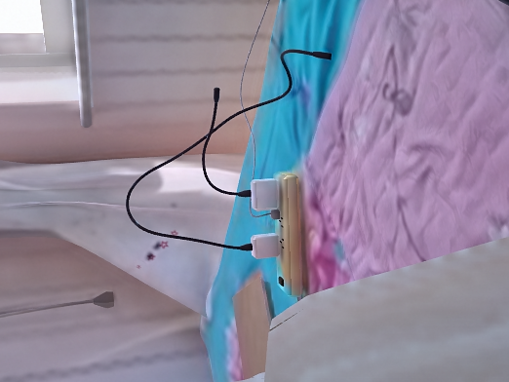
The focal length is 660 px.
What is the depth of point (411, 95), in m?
0.618
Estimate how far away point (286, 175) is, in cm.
96.0
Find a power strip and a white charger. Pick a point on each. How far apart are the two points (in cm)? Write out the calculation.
Power strip: pixel (287, 271), depth: about 97.2 cm
White charger: pixel (258, 250), depth: about 98.6 cm
Offset across the image: about 5.1 cm
Depth offset = 98.6 - 97.2 = 1.4 cm
Distance = sqrt(offset across the image^2 + depth offset^2) = sqrt(5.1^2 + 1.4^2) = 5.3 cm
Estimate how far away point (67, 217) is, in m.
1.697
